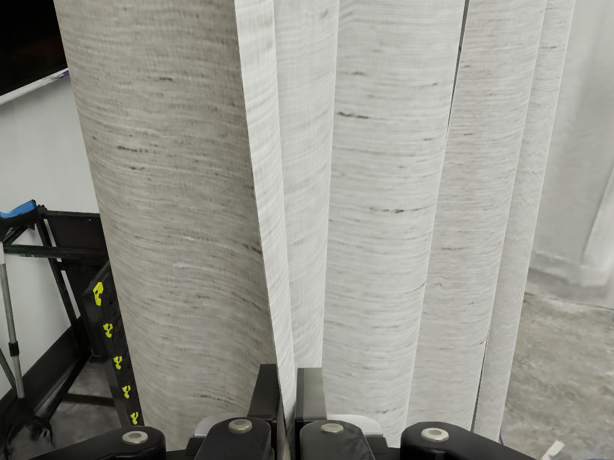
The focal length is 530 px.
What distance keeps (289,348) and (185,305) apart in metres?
0.159

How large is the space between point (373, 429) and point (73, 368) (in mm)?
1960

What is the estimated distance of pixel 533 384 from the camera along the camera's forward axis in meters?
1.832

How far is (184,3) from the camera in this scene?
0.183m

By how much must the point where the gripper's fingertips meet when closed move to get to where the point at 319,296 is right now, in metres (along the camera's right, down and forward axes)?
(0.008, -0.027, 0.023)

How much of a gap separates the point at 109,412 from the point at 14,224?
704mm

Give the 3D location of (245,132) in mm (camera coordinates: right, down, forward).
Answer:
(-23, -37, 198)

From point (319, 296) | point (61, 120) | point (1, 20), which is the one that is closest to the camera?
point (319, 296)

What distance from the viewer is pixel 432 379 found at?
53.8 centimetres

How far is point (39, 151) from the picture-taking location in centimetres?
156.7

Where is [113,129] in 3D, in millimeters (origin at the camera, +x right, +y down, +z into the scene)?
(-81, -42, 219)

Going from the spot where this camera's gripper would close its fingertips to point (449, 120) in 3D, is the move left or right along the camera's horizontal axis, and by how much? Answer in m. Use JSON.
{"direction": "right", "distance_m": 0.085}

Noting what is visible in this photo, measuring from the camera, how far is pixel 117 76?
0.204 m

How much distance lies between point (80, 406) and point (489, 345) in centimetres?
147.1

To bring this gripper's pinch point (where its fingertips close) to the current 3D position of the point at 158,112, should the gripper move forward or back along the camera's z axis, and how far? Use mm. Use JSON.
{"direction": "forward", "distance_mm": 60}

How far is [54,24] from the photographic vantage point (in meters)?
1.505

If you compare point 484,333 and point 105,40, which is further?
point 484,333

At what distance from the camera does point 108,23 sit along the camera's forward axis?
194mm

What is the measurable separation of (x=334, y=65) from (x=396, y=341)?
0.228 metres

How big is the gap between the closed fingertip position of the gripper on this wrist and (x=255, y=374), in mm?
125

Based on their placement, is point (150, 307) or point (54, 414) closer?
point (150, 307)

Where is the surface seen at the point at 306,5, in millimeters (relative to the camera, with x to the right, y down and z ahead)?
(0, -49, 115)

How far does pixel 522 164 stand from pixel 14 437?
5.633 feet

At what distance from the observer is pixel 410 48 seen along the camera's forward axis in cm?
24.3

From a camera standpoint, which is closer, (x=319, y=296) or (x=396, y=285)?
(x=319, y=296)

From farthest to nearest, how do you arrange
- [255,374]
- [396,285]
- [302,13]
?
[396,285] > [255,374] > [302,13]

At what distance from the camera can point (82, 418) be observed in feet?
5.589
